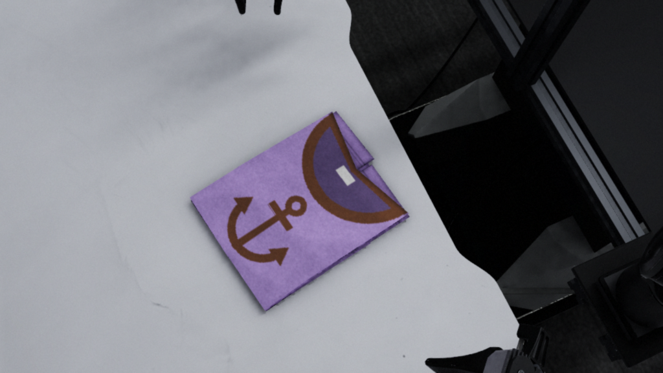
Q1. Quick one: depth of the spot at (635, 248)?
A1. 32.2 in

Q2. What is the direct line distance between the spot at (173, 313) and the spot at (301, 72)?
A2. 13.7 in

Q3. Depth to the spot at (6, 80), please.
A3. 35.1 in

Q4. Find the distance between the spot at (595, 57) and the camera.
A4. 37.2 in

